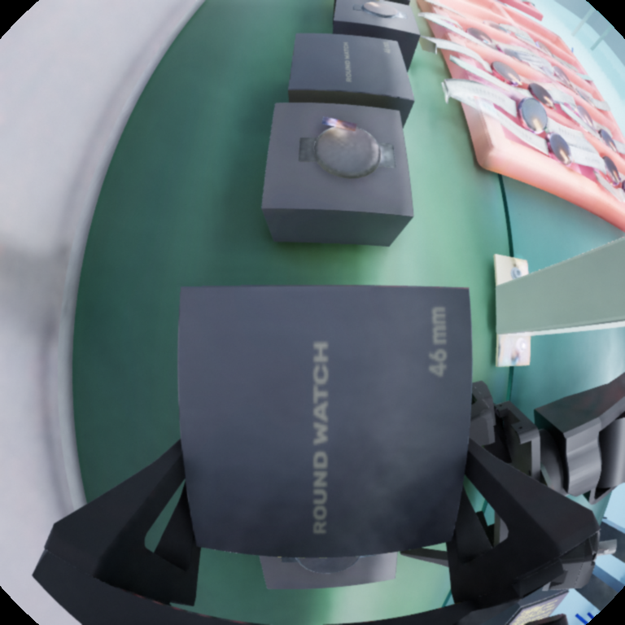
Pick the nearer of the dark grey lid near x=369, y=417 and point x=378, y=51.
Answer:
the dark grey lid near x=369, y=417
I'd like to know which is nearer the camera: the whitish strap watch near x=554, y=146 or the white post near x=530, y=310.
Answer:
the white post
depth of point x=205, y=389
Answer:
around 3.2 in
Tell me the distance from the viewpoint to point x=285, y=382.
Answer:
around 3.2 in
